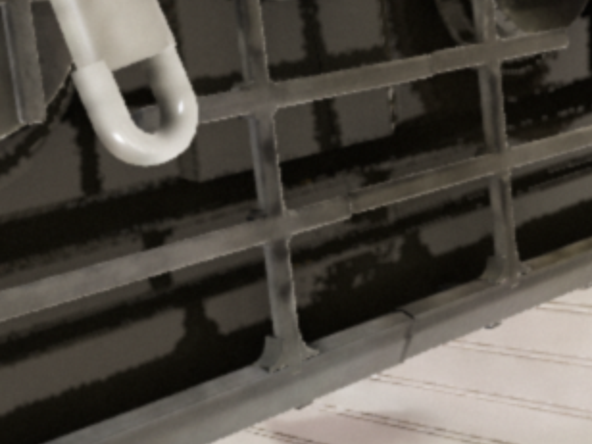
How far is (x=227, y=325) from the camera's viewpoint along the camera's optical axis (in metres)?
0.519

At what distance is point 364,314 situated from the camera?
0.578m

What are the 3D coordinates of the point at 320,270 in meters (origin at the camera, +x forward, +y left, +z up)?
(0.556, -0.010, -0.021)

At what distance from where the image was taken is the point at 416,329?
21.98 inches

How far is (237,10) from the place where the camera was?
480 millimetres

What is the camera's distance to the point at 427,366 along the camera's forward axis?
3.832ft

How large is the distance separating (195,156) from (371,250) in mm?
97

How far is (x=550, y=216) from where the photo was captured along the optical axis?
2.239ft

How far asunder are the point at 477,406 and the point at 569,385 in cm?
10.1

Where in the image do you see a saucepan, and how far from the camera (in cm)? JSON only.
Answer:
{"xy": [120, 8], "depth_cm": 30.3}

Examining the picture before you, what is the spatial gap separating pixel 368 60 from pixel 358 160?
5.2 centimetres

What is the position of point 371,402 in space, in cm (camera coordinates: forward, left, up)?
(122.6, -7.3, -17.4)

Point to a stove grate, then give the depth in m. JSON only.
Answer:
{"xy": [564, 270], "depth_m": 0.636}

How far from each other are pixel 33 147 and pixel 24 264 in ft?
0.164

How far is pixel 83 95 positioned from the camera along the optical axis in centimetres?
30.2

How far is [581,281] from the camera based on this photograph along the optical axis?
2.150 feet
